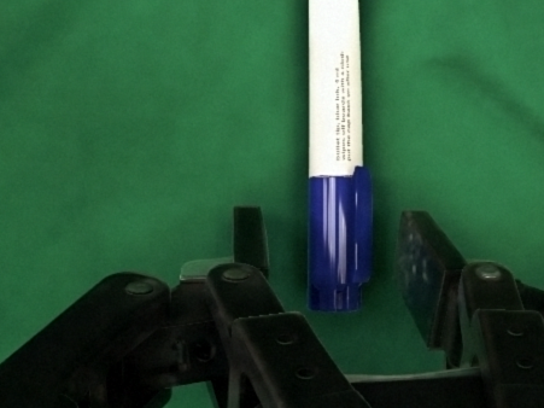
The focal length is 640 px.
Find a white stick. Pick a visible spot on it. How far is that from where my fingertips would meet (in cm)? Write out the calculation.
Where the fingertips would meet: at (328, 240), depth ≈ 16.9 cm
White stick: at (337, 76), depth ≈ 17.6 cm
Ahead = object depth − fingertip depth = 17.6 − 16.9 = 0.7 cm
Right of the fingertips ≈ 0.3 cm
Down from the fingertips ≈ -4.4 cm
Total distance = √(ahead² + right² + down²) = √(0.7² + 0.3² + (-4.4)²) = 4.5 cm
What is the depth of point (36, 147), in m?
0.185
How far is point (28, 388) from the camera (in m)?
0.083
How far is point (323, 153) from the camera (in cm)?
17.2
